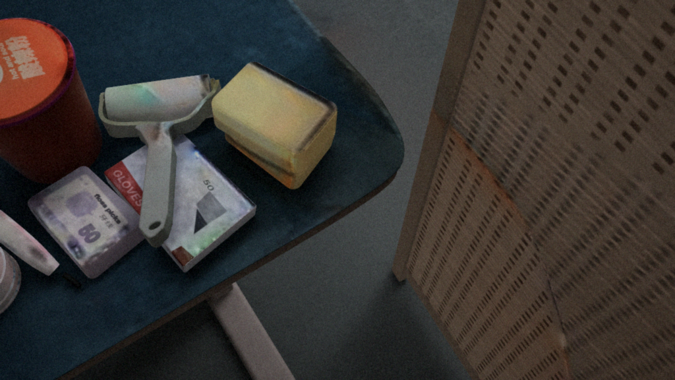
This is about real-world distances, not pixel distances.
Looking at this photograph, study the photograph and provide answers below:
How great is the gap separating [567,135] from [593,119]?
0.153 feet

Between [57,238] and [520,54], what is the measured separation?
0.472 m

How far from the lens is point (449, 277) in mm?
1102

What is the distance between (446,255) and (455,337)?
23.3 centimetres

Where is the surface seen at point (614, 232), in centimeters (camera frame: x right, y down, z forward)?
(27.3, 4.2, 63.1)

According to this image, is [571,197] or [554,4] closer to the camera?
[554,4]

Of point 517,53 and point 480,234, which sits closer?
point 517,53

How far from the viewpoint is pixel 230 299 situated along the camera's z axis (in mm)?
1322

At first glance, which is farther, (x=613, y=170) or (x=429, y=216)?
(x=429, y=216)

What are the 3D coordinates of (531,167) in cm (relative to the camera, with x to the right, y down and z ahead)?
(21.6, -2.5, 71.0)

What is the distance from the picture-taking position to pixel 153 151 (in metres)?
0.591

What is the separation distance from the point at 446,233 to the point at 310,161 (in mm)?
469

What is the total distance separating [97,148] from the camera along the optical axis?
2.088 ft

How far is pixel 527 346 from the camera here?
0.937 meters

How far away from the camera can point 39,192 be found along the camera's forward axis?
595mm

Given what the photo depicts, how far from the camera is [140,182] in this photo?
0.600 meters

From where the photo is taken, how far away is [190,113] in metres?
0.640
